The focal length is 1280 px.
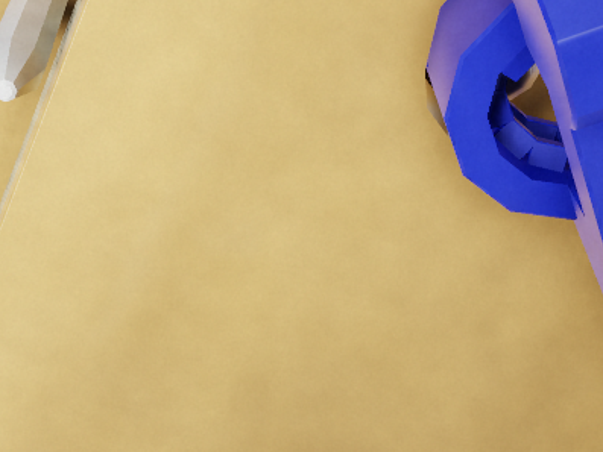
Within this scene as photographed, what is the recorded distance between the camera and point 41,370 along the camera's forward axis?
0.13 m

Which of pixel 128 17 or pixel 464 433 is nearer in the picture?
pixel 128 17

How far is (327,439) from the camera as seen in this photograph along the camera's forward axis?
0.14m

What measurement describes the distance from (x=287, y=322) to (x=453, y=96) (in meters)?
0.04

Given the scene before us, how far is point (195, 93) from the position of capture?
0.389 feet

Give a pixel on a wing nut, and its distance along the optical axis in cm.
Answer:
(588, 35), 8.3 cm

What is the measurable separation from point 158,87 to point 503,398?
0.05 meters

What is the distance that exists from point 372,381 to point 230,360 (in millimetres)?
15

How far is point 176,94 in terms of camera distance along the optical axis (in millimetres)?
118

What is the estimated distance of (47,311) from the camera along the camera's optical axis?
0.13m

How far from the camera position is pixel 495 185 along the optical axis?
0.11m

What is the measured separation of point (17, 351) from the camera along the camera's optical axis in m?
0.13

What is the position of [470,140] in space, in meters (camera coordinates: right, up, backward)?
(0.014, 0.007, -0.109)

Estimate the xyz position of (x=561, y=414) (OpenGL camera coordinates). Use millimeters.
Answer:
(28, -20, -139)

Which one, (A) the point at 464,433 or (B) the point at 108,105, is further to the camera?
(A) the point at 464,433

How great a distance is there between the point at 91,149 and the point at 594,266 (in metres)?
0.05

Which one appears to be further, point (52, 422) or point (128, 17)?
point (52, 422)

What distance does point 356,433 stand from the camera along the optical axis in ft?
0.46
